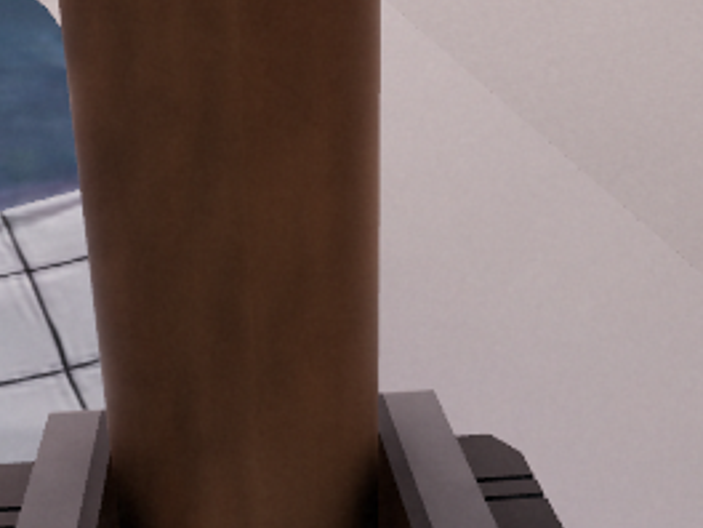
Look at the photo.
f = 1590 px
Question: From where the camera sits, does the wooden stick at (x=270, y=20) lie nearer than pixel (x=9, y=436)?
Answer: yes

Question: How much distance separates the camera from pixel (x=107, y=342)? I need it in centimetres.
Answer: 13.1

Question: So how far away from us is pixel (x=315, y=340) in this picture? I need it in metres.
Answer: 0.127

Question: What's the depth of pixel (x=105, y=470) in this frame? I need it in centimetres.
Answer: 13.9

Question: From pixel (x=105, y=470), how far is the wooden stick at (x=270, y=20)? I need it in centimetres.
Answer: 4.9

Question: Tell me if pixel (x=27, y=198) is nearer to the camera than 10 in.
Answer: no

